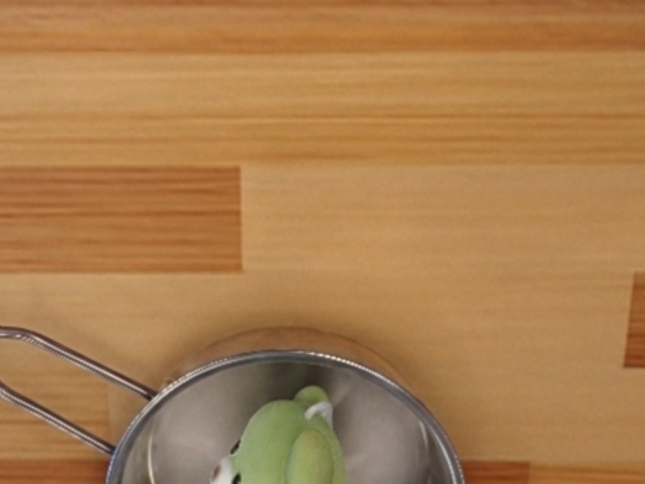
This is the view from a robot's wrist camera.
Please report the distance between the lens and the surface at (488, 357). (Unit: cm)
Approximately 28.0 cm
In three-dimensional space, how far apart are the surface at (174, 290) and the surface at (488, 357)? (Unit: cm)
Approximately 9.0 cm
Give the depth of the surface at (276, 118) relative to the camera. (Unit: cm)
Approximately 25.7 cm
